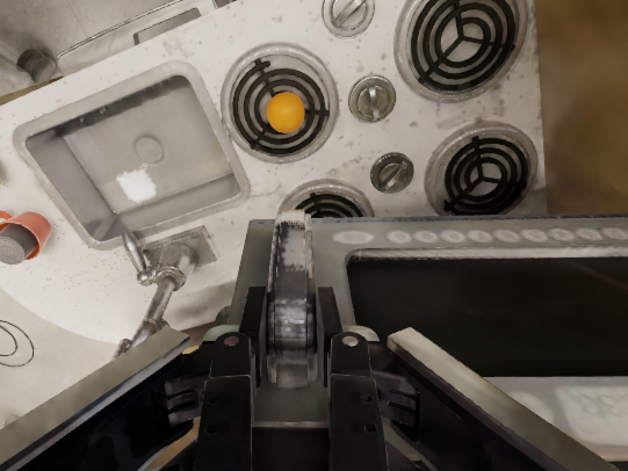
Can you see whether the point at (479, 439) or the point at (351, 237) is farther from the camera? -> the point at (351, 237)
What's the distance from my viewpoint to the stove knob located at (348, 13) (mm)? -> 414 millimetres
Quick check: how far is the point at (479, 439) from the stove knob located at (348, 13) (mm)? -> 414 millimetres
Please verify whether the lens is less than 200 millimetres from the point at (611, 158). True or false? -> false
